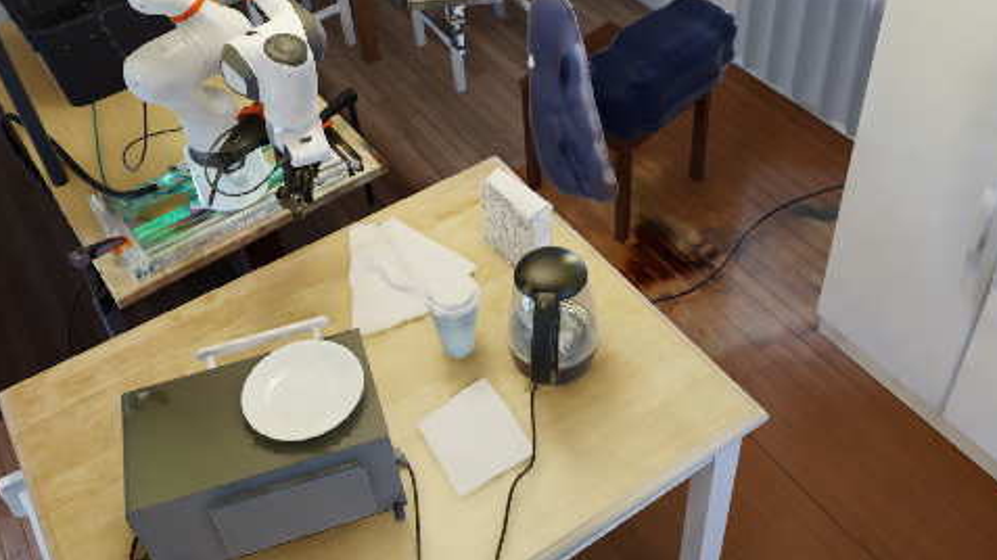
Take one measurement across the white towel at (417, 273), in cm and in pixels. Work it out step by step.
Physical size ≈ 23.4 cm
Opposite edges: (349, 277), (474, 271)
Size in the image = √((474 - 349)² + (277 - 271)²) = 125 px
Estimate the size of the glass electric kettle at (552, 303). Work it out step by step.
Physical size ≈ 21.3 cm
Opposite edges: (552, 247), (552, 384)
Size in the image = 384 - 247 = 137 px
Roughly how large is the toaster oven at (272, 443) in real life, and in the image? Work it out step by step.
Physical size ≈ 35.5 cm
Opposite edges: (123, 491), (382, 409)
Size in the image = √((382 - 123)² + (491 - 409)²) = 272 px
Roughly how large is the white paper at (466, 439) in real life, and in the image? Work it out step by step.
Physical size ≈ 13.9 cm
Opposite edges: (436, 458), (511, 414)
Size in the image = √((511 - 436)² + (458 - 414)²) = 87 px
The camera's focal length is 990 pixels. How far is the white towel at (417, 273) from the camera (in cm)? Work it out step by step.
Distance = focal length × physical size / size in the image = 990 × 23.4 / 125 = 185.3 cm
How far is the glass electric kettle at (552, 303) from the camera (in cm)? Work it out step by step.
Distance = focal length × physical size / size in the image = 990 × 21.3 / 137 = 153.9 cm
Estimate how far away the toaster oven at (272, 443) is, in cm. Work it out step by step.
Distance = focal length × physical size / size in the image = 990 × 35.5 / 272 = 129.2 cm
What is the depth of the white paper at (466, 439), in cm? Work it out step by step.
Distance = focal length × physical size / size in the image = 990 × 13.9 / 87 = 158.2 cm
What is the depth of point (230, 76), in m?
1.590
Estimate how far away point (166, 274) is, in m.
1.964
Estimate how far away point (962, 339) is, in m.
2.309
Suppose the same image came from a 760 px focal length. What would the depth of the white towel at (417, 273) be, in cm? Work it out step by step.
Distance = focal length × physical size / size in the image = 760 × 23.4 / 125 = 142.3 cm
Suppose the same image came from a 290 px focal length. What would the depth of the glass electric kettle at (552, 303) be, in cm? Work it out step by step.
Distance = focal length × physical size / size in the image = 290 × 21.3 / 137 = 45.1 cm
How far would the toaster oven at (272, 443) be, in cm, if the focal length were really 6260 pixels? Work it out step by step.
Distance = focal length × physical size / size in the image = 6260 × 35.5 / 272 = 817.0 cm
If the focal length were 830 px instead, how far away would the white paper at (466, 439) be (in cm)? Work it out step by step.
Distance = focal length × physical size / size in the image = 830 × 13.9 / 87 = 132.6 cm
